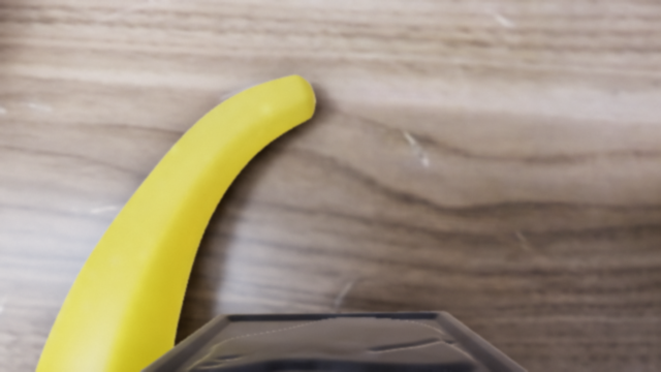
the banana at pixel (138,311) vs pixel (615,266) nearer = The banana at pixel (138,311).
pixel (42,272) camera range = 0.143 metres.
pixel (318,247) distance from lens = 0.142 metres.
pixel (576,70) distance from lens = 0.147 metres.
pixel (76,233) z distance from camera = 0.144 metres.
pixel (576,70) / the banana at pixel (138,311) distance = 0.155 metres.
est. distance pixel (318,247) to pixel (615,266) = 0.096 metres.
